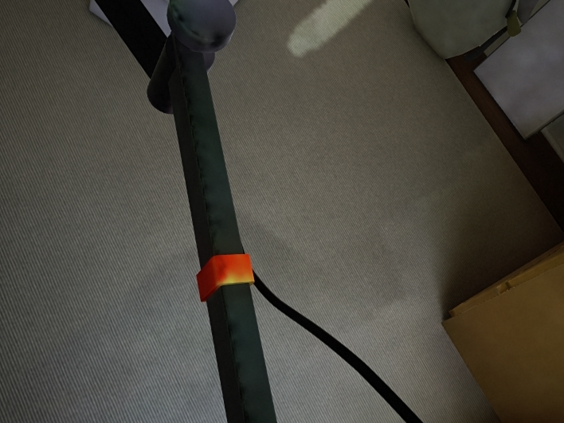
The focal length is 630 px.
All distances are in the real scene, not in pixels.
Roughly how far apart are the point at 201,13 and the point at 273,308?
1326 millimetres

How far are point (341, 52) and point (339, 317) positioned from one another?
3.004 ft

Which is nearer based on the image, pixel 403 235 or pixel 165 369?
pixel 165 369

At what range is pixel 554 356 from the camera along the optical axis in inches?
59.21

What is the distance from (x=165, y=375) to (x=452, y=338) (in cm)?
81.7

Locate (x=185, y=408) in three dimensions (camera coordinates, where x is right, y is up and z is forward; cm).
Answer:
(-21.8, -44.4, 141.3)

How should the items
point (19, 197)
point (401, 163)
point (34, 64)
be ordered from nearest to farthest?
point (19, 197), point (34, 64), point (401, 163)

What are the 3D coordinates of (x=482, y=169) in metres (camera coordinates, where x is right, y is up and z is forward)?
(0.672, 0.142, 2.116)

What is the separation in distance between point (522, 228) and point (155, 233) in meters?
1.212

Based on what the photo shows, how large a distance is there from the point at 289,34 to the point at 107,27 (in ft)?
1.918

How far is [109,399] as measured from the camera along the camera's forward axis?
1359 mm

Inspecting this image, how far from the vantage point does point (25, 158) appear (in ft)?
4.979

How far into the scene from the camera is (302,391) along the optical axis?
1.537 metres

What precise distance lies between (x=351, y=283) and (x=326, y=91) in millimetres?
642

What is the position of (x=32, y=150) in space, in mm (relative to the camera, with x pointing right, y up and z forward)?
(-612, 148, 1533)

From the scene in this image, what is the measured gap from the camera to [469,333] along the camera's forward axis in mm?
1705

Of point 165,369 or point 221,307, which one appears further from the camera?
point 165,369

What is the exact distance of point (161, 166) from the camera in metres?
1.652

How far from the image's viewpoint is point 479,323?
1666 mm

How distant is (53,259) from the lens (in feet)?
4.730

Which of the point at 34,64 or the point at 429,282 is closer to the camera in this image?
the point at 34,64

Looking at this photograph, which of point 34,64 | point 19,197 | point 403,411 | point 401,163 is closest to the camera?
point 403,411

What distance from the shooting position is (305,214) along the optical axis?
1763 millimetres
